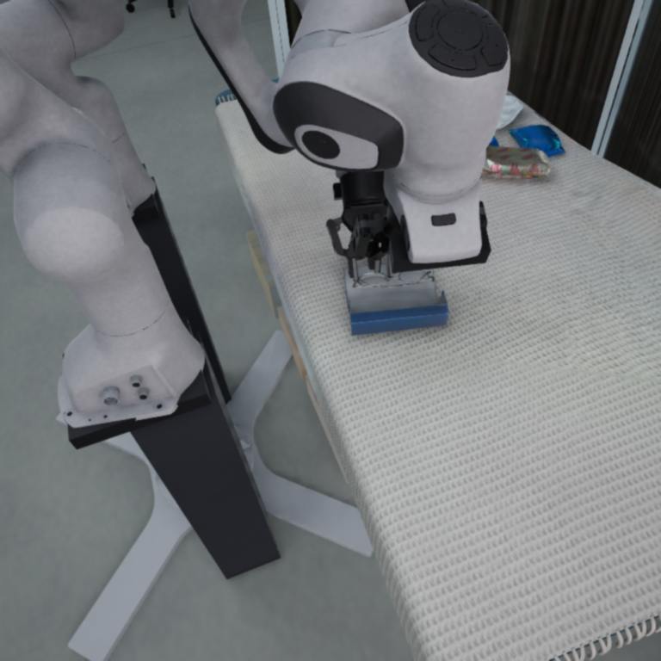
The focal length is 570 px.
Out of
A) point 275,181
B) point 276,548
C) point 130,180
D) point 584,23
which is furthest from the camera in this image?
point 584,23

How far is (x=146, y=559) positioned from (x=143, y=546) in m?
0.04

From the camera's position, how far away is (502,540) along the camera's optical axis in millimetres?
697

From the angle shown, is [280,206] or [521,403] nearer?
[521,403]

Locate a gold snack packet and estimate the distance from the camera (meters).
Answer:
[515,163], 1.149 meters

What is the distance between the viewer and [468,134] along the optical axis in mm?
420

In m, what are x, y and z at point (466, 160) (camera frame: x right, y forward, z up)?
(0.107, 0.450, 0.135)

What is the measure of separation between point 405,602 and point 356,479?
0.555 feet

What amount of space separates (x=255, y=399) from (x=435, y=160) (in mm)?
1352

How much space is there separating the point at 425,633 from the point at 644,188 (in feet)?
3.00

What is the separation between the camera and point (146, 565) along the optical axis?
1416 mm

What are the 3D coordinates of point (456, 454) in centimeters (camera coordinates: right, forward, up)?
(17.2, 77.7, -17.0)

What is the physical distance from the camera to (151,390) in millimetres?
822

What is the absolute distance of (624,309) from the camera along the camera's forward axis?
36.36 inches

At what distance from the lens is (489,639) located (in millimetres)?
628

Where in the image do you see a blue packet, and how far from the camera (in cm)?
(540, 139), 121.9 cm

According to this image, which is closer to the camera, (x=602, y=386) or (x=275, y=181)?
(x=602, y=386)

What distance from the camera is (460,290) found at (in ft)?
3.21

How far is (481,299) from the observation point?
3.148 ft
